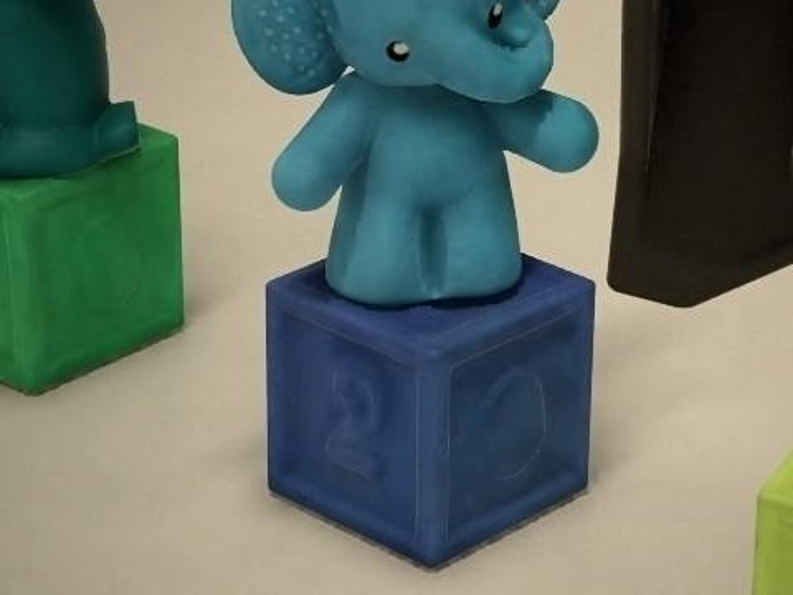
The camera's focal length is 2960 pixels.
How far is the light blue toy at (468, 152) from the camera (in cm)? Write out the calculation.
Real size ≈ 7.0 cm
Opposite edges: (280, 152), (594, 152)
Size in the image = 594 − 280 = 314 px
Depth = focal length × real size ÷ size in the image = 2960 × 7.0 ÷ 314 = 66.0 cm
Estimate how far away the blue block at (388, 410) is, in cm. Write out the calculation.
Real size ≈ 7.4 cm
Opposite edges: (266, 410), (591, 410)
Size in the image = 591 − 266 = 325 px
Depth = focal length × real size ÷ size in the image = 2960 × 7.4 ÷ 325 = 67.4 cm
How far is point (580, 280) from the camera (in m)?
0.662
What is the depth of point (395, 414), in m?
0.643
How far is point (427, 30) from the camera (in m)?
0.620
